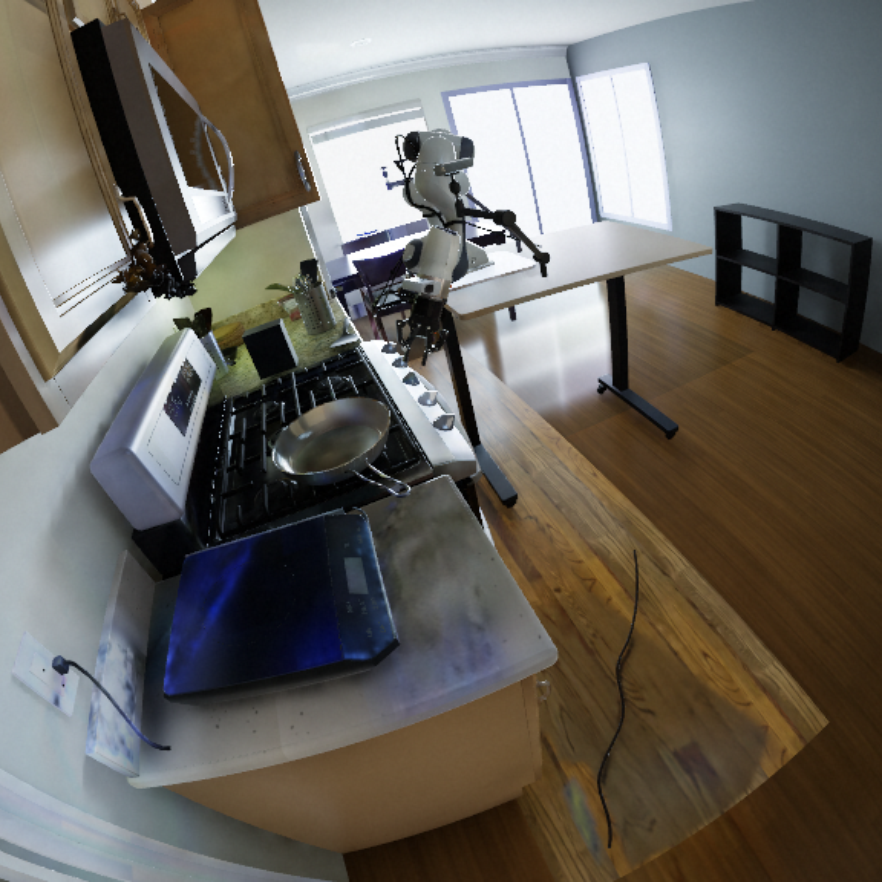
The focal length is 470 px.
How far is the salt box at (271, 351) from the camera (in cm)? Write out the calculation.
Physical size ≈ 17.8 cm
Edges: (260, 324), (280, 373)
Size in the image = √((280 − 260)² + (373 − 324)²) = 53 px
Depth = focal length × physical size ÷ size in the image = 470 × 17.8 ÷ 53 = 157.8 cm
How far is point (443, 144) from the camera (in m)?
1.100
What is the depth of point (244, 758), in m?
0.502
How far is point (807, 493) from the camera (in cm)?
153.1
